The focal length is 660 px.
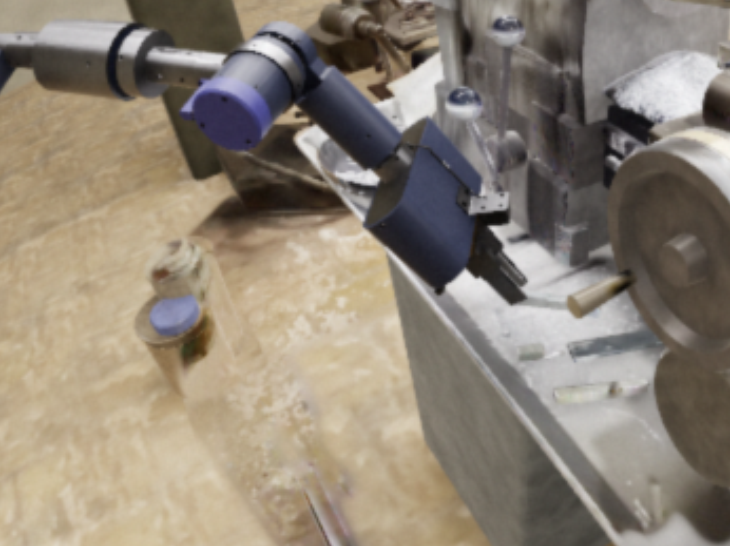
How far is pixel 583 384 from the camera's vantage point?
0.637 metres

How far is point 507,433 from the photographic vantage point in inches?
37.54

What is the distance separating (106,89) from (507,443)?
75.1cm

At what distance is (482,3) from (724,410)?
564mm

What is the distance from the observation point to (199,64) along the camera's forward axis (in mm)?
508

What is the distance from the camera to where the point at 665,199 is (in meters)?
0.396

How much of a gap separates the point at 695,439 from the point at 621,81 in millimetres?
380

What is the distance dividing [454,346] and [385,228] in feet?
1.814

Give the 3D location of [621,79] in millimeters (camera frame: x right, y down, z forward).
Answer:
(270, -213, 655)

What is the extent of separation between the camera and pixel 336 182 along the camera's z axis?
0.942 m

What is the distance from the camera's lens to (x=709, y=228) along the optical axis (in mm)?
364

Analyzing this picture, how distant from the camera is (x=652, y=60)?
658 millimetres

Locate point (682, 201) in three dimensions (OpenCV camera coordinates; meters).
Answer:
(0.196, -0.049, 0.380)

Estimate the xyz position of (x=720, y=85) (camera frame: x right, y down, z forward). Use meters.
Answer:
(0.255, -0.143, 0.424)

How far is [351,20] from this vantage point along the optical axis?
77.29 inches

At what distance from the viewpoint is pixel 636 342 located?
67.2 centimetres

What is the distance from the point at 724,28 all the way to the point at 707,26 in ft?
0.109
